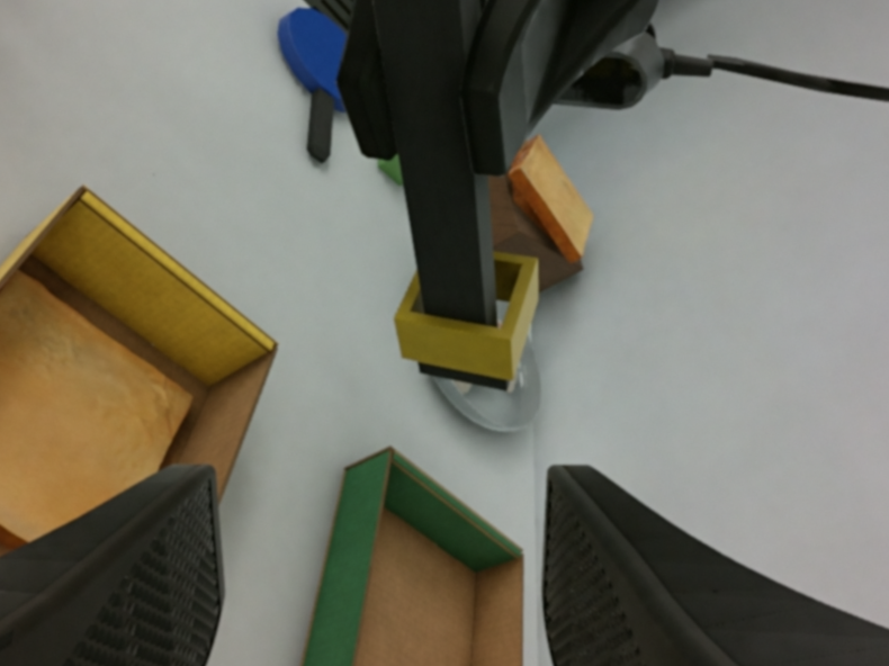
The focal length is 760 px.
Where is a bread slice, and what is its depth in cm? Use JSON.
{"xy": [544, 189], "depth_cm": 78.1}
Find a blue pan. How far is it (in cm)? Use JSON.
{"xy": [312, 60], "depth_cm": 71.9}
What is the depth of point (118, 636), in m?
0.075
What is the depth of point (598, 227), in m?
0.897
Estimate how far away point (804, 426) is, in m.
0.564
